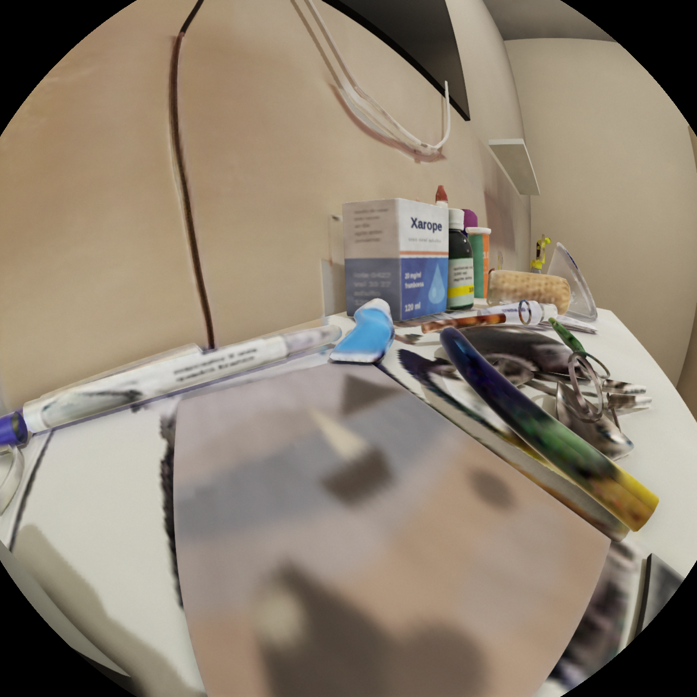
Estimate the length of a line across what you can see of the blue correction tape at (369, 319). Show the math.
True size ≈ 2.1 cm
Opposite edges: (354, 327), (389, 349)
Apparent size = √((389 - 354)² + (349 - 327)²) = 41 px
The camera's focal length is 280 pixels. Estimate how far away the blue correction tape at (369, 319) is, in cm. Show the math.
Depth = focal length · true size / apparent size = 280 · 2.1 / 41 = 14.3 cm
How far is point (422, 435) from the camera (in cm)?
7.6
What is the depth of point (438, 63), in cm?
28.6
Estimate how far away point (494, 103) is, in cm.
60.2
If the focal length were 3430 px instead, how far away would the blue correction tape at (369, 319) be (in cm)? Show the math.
Depth = focal length · true size / apparent size = 3430 · 2.1 / 41 = 175.7 cm
